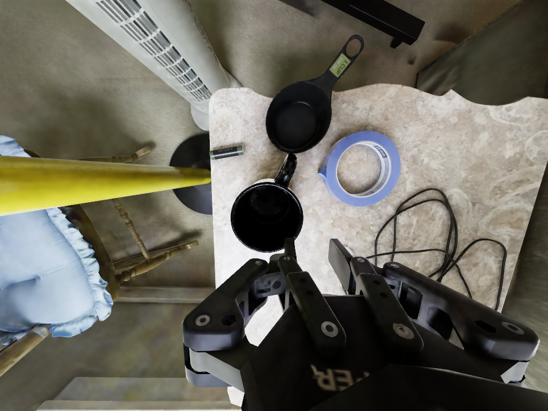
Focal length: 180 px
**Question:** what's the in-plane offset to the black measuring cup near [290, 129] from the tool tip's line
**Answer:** left 0.7 cm / up 12.6 cm

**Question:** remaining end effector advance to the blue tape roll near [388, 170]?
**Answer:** 11.9 cm

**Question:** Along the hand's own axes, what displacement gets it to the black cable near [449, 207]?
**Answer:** right 25.1 cm / up 0.8 cm / forward 13.5 cm

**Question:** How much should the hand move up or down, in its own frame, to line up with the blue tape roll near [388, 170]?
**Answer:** up 6.6 cm

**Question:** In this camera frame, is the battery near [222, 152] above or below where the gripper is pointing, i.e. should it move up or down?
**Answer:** up

